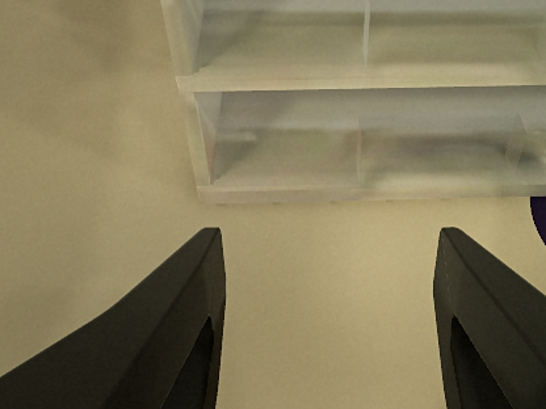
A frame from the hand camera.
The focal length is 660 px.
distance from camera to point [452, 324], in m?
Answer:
Maybe 0.098m.
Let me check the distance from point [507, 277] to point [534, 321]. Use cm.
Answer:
roughly 1.3cm
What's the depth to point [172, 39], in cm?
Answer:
The camera is 25.4cm from point [172, 39].
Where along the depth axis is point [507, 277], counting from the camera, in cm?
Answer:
Roughly 8.2cm from the viewpoint.
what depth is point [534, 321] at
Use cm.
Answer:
7.0cm, roughly.
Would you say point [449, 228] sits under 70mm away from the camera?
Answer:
No
